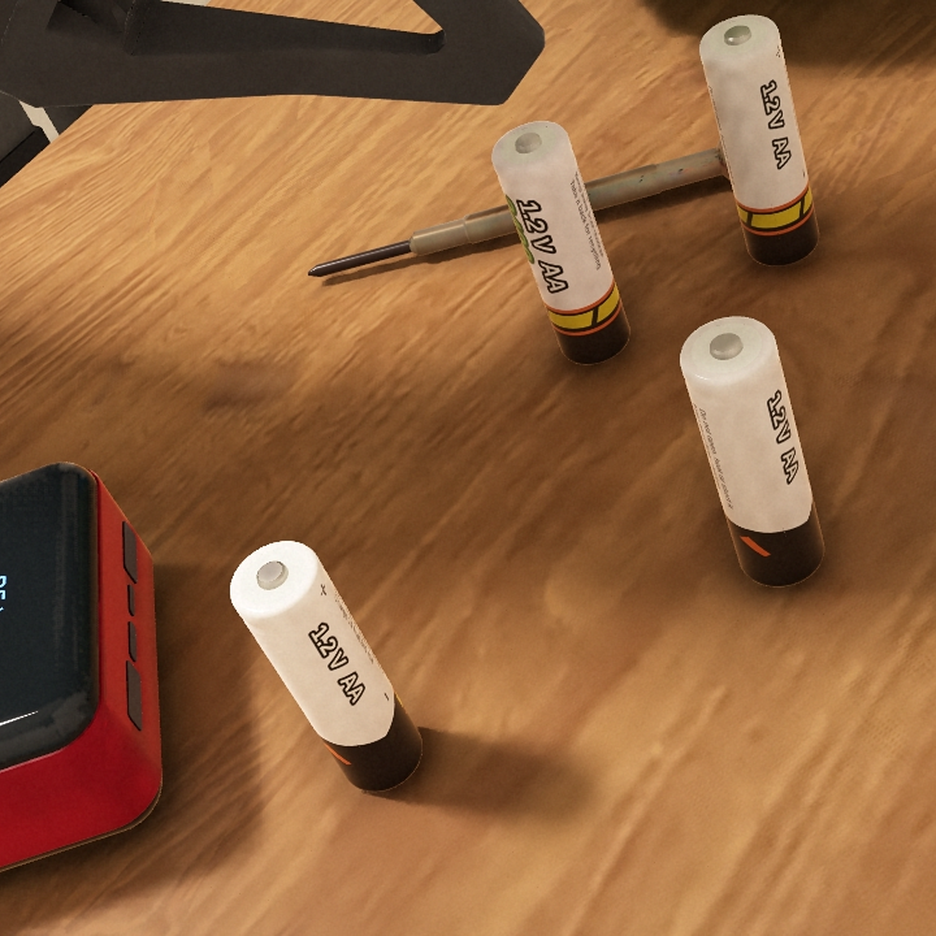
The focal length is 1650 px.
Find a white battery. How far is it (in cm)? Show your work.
Position in the image: (753, 85)
Edges: (722, 148), (799, 133)
Apparent size = sqrt((799 - 722)^2 + (148 - 133)^2) = 78 px
Actual size ≈ 1.4 cm
Distance from the camera = focal length * actual size / apparent size = 1650 * 1.4 / 78 = 29.6 cm
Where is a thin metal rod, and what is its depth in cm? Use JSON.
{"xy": [642, 185], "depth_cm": 34.6}
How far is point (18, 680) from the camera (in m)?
0.27
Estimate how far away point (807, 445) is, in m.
0.29
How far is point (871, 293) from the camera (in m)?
0.31
